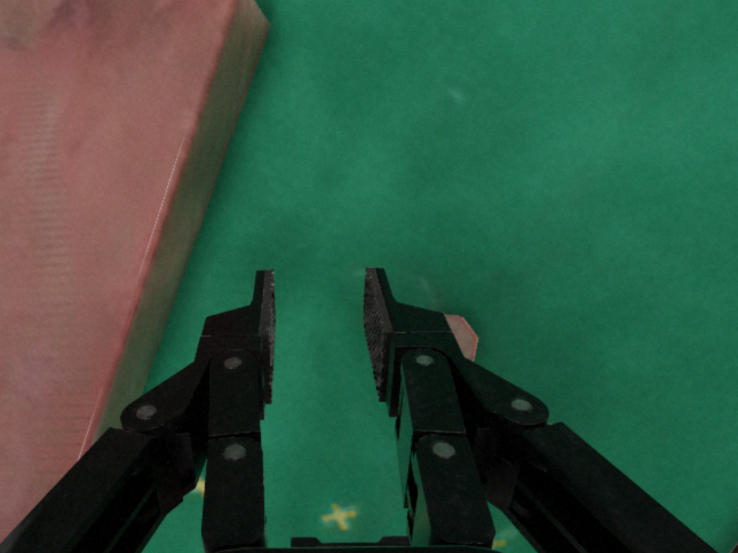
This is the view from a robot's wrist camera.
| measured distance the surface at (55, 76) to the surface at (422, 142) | 126 millimetres. |
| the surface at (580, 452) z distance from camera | 101 millimetres. |
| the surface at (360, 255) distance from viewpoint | 219 millimetres. |
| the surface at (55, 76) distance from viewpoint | 155 millimetres. |
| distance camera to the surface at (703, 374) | 230 millimetres. |
